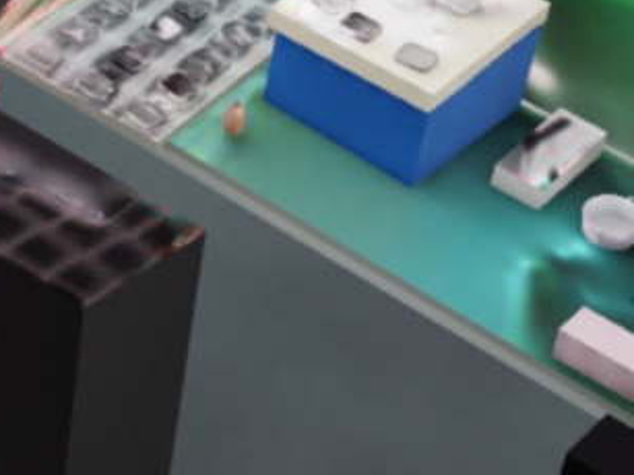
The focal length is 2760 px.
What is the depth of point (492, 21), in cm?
318.6
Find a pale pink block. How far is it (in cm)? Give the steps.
Location: (575, 339)
Endpoints: (589, 377), (618, 326)
Size in pixels = √((618 − 589)² + (377 − 326)²) = 59 px
True size ≈ 6.3 cm
Depth = focal length × true size / size in pixels = 2760 × 6.3 / 59 = 294.7 cm
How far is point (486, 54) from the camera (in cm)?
314.1
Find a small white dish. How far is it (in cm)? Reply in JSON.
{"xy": [612, 234], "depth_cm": 309.2}
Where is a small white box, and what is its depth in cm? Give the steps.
Location: (575, 145)
Endpoints: (528, 135), (569, 181)
Size in pixels = √((569 − 528)² + (181 − 135)²) = 62 px
True size ≈ 7.0 cm
Depth = focal length × true size / size in pixels = 2760 × 7.0 / 62 = 311.6 cm
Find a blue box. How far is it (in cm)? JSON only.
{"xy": [488, 52], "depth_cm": 314.3}
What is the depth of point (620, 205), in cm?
314.5
